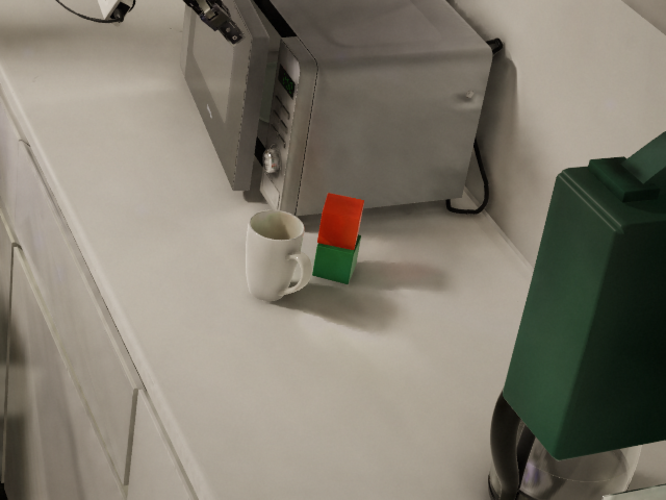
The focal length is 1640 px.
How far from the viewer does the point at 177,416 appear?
1.88 m

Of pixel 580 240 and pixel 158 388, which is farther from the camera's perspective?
pixel 158 388

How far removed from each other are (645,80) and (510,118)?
330mm

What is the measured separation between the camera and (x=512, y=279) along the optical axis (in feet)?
7.28

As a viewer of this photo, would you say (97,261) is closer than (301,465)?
No

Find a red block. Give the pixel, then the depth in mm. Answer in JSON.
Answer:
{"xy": [331, 231], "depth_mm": 2119}

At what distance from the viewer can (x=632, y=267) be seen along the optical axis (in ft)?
4.37

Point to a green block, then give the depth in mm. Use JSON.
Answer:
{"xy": [333, 268], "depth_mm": 2141}

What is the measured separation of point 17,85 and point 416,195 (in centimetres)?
63.4

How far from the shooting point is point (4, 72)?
248.9 centimetres

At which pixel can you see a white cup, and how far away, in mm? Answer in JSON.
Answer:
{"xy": [280, 244], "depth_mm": 2030}

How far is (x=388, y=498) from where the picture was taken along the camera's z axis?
5.968ft

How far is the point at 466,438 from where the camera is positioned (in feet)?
6.32

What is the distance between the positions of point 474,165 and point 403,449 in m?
0.60

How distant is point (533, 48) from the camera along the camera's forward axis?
218.1cm

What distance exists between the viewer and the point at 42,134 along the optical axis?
7.717ft

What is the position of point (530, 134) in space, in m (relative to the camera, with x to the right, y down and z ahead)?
(0.266, -0.155, 2.212)

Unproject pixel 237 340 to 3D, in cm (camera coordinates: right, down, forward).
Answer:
(-11.7, 11.1, 201.8)

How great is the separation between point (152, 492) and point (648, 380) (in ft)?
2.56

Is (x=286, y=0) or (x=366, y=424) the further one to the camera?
(x=286, y=0)
